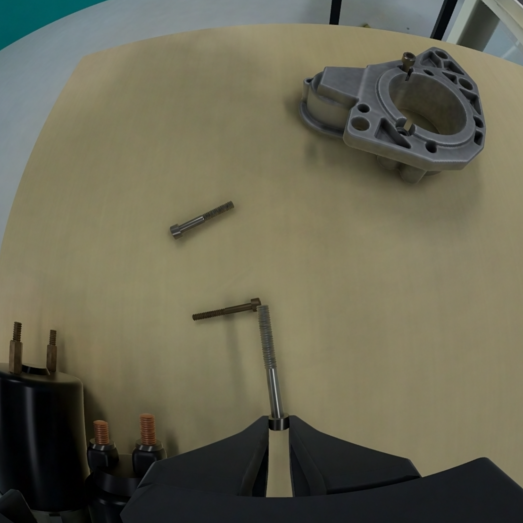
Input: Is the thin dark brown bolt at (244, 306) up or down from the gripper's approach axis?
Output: up
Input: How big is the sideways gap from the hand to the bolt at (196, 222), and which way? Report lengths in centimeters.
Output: 4.7 cm to the left
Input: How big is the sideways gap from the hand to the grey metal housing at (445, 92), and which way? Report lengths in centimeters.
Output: 11.8 cm to the right
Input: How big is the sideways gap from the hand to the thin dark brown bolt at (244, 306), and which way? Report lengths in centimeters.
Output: 1.7 cm to the left
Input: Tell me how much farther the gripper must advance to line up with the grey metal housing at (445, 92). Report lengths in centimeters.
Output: 3.9 cm
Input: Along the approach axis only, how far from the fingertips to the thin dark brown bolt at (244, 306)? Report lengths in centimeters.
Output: 3.5 cm
